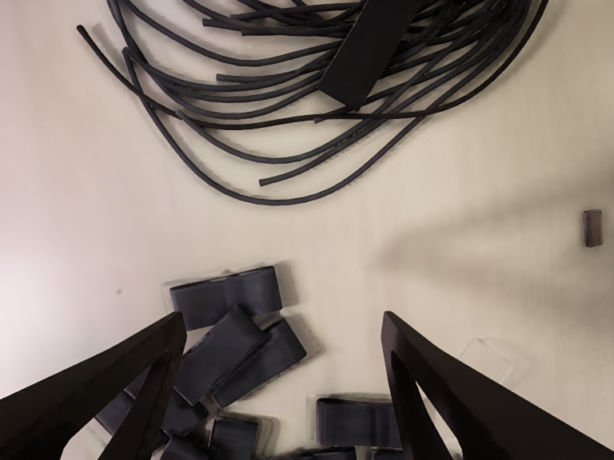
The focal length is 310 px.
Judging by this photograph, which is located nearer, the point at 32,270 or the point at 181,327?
the point at 181,327

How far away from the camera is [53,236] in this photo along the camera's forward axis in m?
0.174

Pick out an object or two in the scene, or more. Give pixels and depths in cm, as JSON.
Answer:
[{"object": "black cords", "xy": [468, 97], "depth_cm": 16.2}]

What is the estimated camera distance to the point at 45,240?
0.175 metres

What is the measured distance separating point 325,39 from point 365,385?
192mm

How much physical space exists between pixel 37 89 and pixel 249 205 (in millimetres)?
129

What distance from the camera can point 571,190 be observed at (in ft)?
0.566

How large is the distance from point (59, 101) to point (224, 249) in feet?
0.389

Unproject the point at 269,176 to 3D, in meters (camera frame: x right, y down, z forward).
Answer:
(-0.021, -0.029, 0.172)

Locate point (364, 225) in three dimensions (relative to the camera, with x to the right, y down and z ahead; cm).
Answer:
(3.2, -0.2, 17.4)

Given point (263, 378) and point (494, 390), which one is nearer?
point (494, 390)

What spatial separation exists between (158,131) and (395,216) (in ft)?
0.449

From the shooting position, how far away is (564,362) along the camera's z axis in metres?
0.179

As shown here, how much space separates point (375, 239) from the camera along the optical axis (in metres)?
0.174

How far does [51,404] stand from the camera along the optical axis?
0.213 feet

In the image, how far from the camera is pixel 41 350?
179 mm

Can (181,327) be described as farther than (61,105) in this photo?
No

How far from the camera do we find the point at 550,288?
17.6cm
